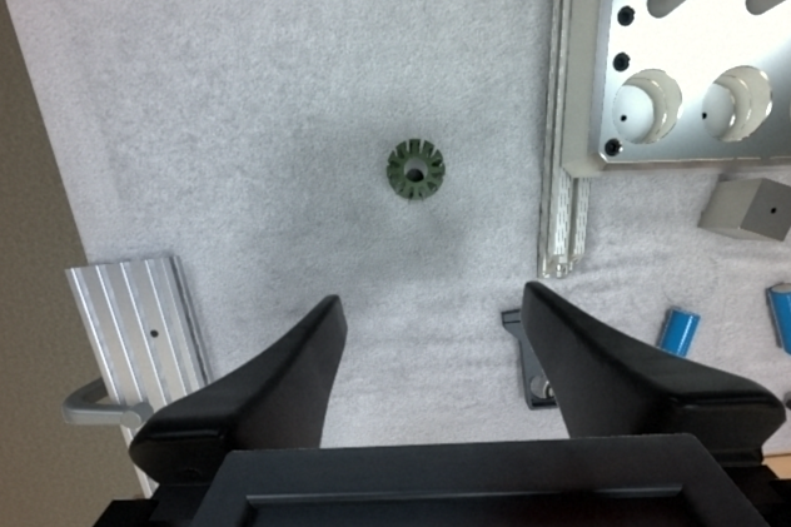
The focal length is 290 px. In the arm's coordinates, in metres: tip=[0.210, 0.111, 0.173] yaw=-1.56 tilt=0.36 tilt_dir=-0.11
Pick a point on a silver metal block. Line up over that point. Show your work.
Silver metal block: at (757, 212)
Where the gripper would land: (420, 261)
Offset right in the image ≈ 0.248 m
Offset up in the image ≈ 0.021 m
Image right, in the arm's axes = (cos(yaw), sin(yaw)) = (cos(-1.56), sin(-1.56)) = (0.011, -1.000)
Image up, in the arm's axes = (-sin(yaw), cos(yaw)) = (1.000, 0.011)
Move = offset right * image right + offset up * image up = 0.248 * (0.011, -1.000) + 0.021 * (1.000, 0.011) = (0.024, -0.248) m
New position = tip + move = (0.210, 0.111) + (0.024, -0.248) = (0.234, -0.137) m
Distance to move = sqrt(0.024^2 + (-0.248)^2) = 0.249 m
Lined up already (within 0.02 m)? 0.249 >= 0.02, so no
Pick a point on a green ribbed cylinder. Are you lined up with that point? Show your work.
Green ribbed cylinder: at (432, 180)
Where the gripper would land: (420, 261)
Offset right in the image ≈ 0.011 m
Offset up in the image ≈ 0.061 m
Image right, in the arm's axes = (cos(yaw), sin(yaw)) = (cos(-1.56), sin(-1.56)) = (0.011, -1.000)
Image up, in the arm's axes = (-sin(yaw), cos(yaw)) = (1.000, 0.011)
Move = offset right * image right + offset up * image up = 0.011 * (0.011, -1.000) + 0.061 * (1.000, 0.011) = (0.061, -0.010) m
New position = tip + move = (0.210, 0.111) + (0.061, -0.010) = (0.271, 0.101) m
Distance to move = sqrt(0.061^2 + (-0.010)^2) = 0.062 m
Lined up (within 0.02 m)? 0.062 >= 0.02, so no
